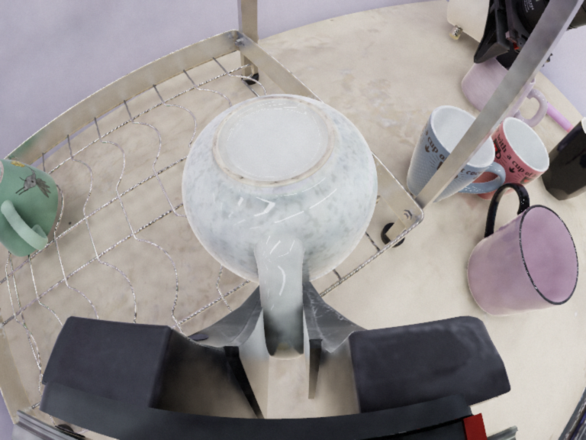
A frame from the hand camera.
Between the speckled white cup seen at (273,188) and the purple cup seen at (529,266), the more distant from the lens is the purple cup.
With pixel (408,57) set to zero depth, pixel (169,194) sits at -12.3 cm.
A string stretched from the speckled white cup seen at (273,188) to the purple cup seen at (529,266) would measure 30.2 cm.
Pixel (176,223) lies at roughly 26.3 cm from the camera.
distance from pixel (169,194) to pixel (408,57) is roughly 41.4 cm
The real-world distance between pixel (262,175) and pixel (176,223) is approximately 18.5 cm.
